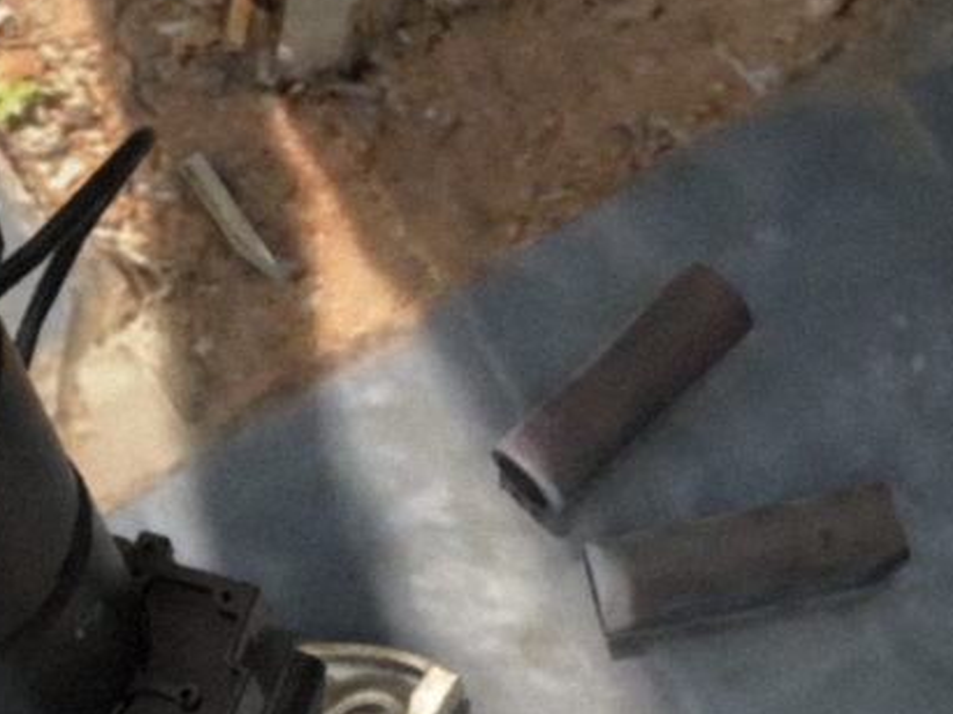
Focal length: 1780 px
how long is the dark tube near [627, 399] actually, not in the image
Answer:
82 millimeters
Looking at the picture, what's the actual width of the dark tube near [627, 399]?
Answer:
26 millimeters
